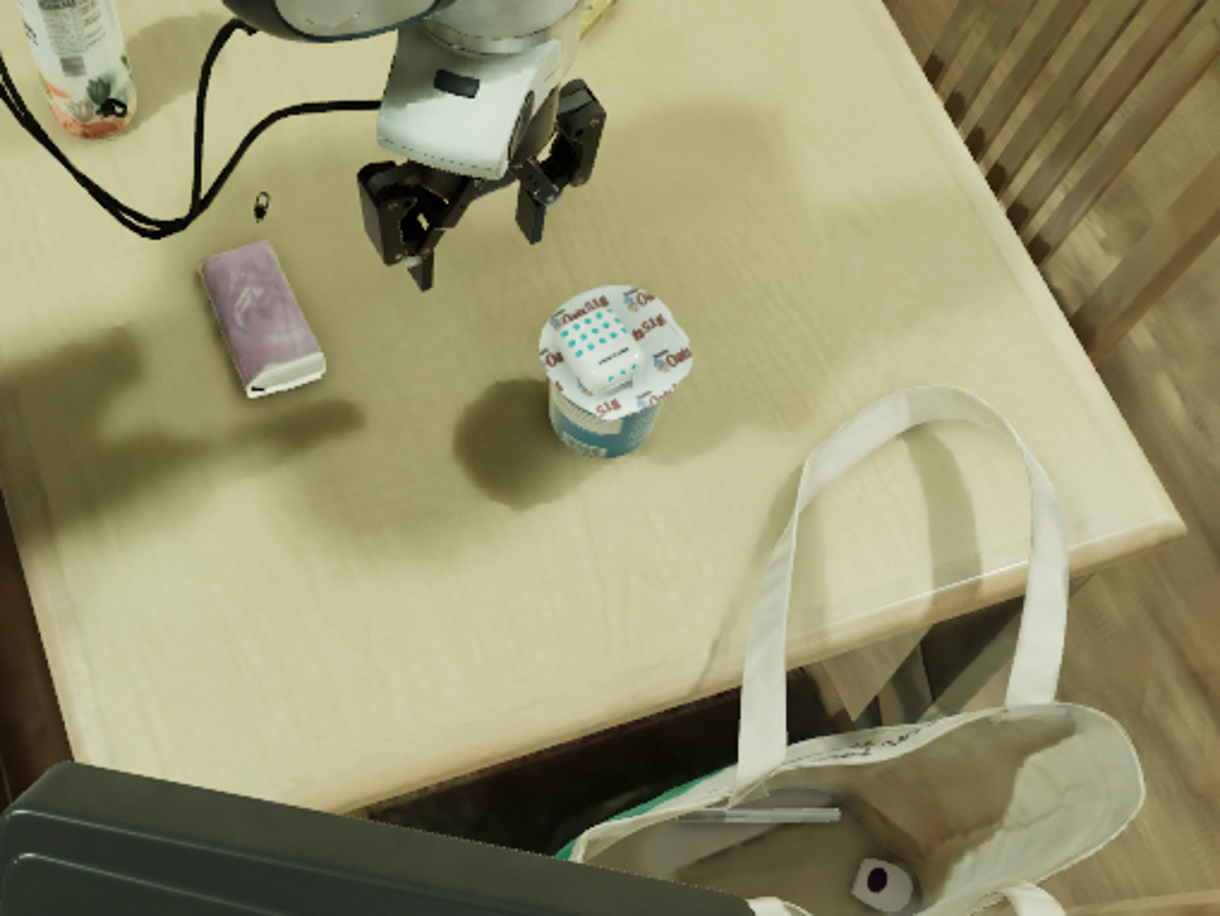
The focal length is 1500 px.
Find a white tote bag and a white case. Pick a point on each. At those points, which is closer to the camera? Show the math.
White tote bag: at (967, 778), depth ≈ 112.5 cm
White case: at (600, 353), depth ≈ 95.2 cm
Compare the depths: 95.2 < 112.5
Closer: white case
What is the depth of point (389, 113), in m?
0.705
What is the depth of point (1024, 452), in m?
0.960
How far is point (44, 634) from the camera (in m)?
0.997
